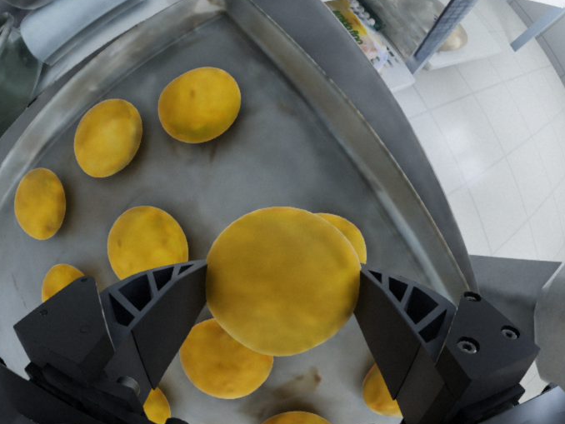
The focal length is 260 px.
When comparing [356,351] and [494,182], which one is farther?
[494,182]

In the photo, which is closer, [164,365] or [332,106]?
[164,365]

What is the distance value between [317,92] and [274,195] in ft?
0.29

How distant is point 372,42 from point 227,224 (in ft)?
3.64

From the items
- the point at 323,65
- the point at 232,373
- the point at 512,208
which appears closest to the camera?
the point at 232,373

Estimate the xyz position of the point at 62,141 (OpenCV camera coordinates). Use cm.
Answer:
(-24.0, -7.4, 20.0)

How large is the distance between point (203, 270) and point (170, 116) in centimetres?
12.4

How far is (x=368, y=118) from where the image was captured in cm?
20.6

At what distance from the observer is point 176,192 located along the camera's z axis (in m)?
0.20

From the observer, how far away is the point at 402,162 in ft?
0.67

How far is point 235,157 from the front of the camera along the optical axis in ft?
0.66

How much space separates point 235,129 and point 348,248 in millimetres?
146

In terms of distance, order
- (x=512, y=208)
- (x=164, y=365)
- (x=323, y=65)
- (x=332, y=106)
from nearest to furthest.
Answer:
1. (x=164, y=365)
2. (x=332, y=106)
3. (x=323, y=65)
4. (x=512, y=208)

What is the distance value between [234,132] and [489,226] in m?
1.51

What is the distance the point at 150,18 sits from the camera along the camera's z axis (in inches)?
6.92

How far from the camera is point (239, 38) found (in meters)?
0.21

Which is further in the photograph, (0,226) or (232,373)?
(0,226)

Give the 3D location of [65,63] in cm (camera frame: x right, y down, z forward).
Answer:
(-44.0, -29.1, 32.2)

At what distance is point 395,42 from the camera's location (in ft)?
3.92

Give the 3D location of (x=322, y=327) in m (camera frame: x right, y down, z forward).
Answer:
(0.015, 0.045, 0.092)

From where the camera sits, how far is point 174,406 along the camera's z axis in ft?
0.60

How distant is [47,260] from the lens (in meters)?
0.19

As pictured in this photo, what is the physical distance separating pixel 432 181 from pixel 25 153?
43.2 centimetres
